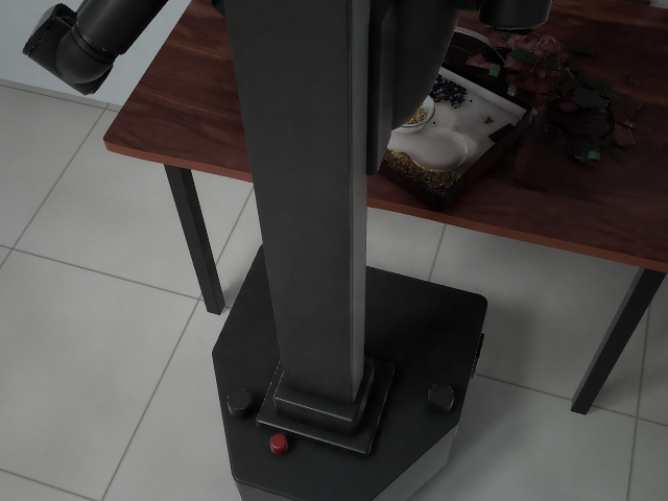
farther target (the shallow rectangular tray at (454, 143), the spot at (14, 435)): spot at (14, 435)
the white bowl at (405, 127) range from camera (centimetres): 156
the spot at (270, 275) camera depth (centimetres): 133
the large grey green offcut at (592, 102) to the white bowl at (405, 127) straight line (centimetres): 39
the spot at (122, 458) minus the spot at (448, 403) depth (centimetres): 29
